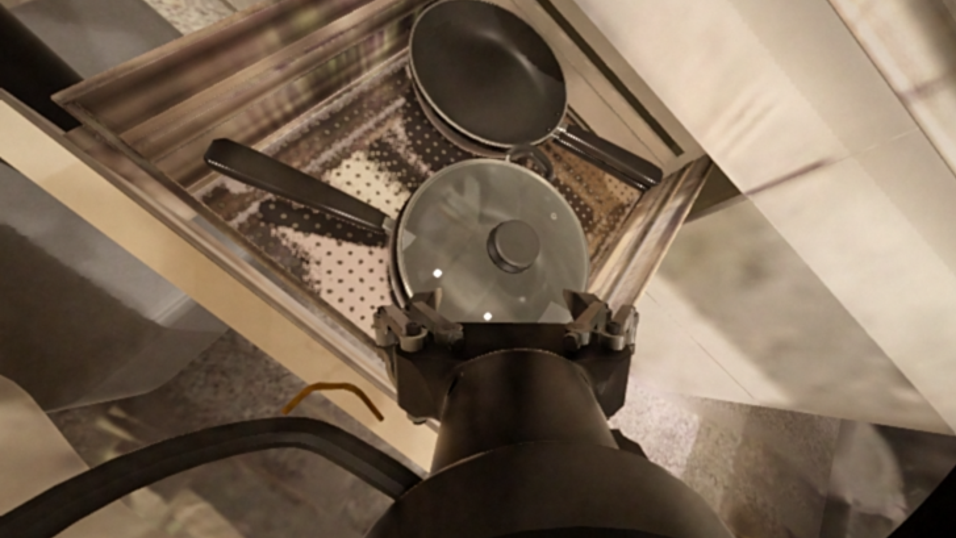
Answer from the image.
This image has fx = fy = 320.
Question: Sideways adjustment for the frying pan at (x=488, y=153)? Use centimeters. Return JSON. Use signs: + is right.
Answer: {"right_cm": -1.0}

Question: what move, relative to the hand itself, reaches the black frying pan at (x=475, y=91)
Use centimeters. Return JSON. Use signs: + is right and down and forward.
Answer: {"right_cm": -2.7, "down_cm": -20.3, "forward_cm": 25.6}

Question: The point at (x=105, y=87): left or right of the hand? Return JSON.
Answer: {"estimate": "left"}

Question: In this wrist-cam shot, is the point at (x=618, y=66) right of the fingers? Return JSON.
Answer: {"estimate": true}

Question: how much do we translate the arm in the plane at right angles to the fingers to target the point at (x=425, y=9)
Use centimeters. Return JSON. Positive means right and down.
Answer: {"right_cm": -8.4, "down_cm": -28.6}

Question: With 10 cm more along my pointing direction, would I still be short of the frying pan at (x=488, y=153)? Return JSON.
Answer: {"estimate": true}

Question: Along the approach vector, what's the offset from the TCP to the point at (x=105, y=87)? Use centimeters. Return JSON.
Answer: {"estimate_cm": 0.9}

